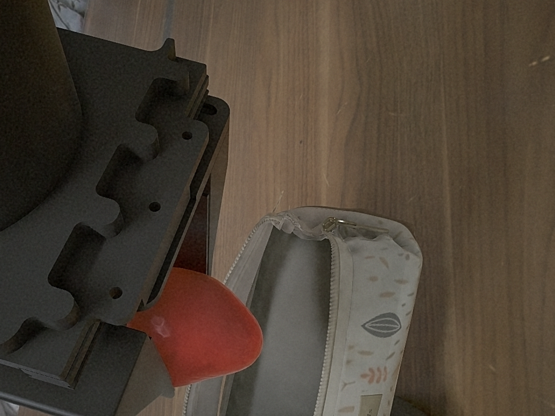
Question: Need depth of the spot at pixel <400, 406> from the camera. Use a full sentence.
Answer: The spot at pixel <400, 406> has a depth from the camera of 33.2 centimetres.

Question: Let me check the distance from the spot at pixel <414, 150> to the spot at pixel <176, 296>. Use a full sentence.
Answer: The segment joining the spot at pixel <414, 150> and the spot at pixel <176, 296> has a length of 27.2 centimetres.

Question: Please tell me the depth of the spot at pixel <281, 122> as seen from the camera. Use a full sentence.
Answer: Measured from the camera, the spot at pixel <281, 122> is 50.0 centimetres away.

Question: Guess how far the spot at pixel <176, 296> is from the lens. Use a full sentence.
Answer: The spot at pixel <176, 296> sits 16.4 centimetres from the camera.

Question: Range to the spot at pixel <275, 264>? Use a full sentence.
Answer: The photo places the spot at pixel <275, 264> at a depth of 30.0 centimetres.

